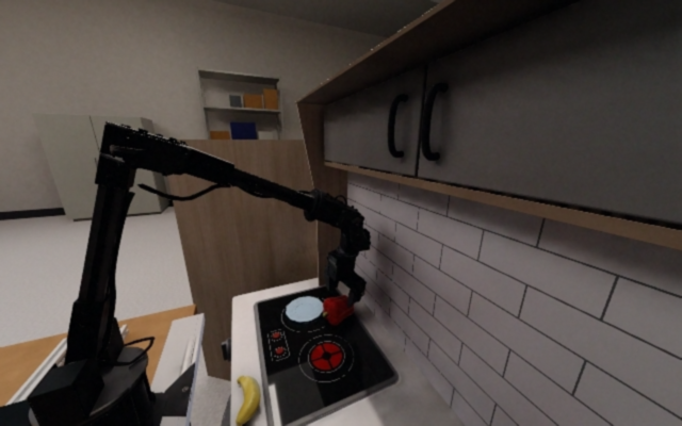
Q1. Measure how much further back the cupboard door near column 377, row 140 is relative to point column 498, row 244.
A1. 76 mm.

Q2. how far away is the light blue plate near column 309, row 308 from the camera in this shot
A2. 503 mm.

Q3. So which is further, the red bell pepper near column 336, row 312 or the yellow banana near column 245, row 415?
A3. The red bell pepper.

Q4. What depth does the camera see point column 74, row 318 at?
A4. 249 mm.

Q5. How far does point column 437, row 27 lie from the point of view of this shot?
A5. 160 mm.

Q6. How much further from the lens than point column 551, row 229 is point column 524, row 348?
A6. 30 mm.

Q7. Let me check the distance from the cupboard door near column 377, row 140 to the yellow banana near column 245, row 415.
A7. 392 mm.

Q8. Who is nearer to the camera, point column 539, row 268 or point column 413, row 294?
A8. Point column 539, row 268.

